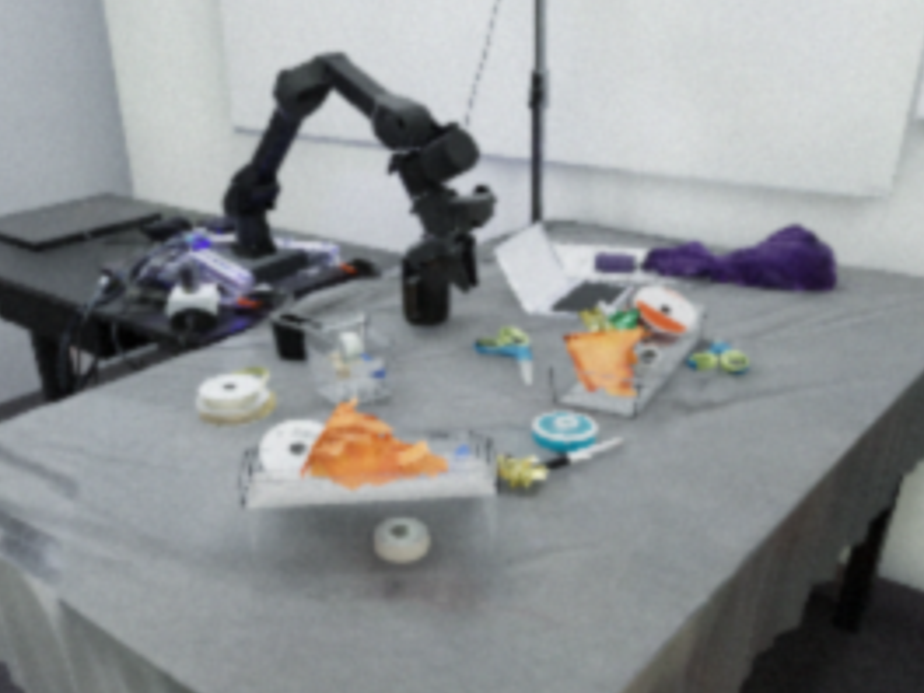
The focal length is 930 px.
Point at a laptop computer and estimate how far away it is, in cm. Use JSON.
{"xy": [92, 215], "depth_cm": 225.4}
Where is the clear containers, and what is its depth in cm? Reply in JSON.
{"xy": [278, 488], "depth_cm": 89.3}
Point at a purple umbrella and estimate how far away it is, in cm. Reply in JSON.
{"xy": [785, 267], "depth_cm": 161.8}
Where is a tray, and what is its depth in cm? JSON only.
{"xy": [645, 386], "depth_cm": 120.0}
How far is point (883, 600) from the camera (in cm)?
194.7
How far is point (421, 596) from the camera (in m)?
0.888
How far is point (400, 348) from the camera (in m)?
1.460
